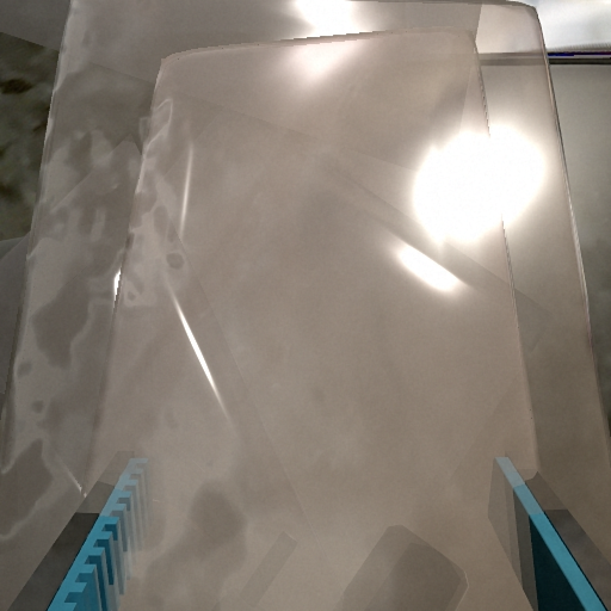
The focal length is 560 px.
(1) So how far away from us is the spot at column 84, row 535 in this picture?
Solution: 3.9 in
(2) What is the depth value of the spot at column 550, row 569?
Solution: 3.7 in
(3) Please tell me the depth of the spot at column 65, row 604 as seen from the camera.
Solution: 3.3 in
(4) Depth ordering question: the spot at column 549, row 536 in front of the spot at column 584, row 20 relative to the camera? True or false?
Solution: true
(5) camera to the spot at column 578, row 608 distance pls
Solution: 3.4 in
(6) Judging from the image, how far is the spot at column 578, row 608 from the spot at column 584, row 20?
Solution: 7.9 in
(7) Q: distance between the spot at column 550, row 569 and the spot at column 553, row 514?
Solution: 0.4 in
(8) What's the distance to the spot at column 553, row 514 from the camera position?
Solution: 4.1 in
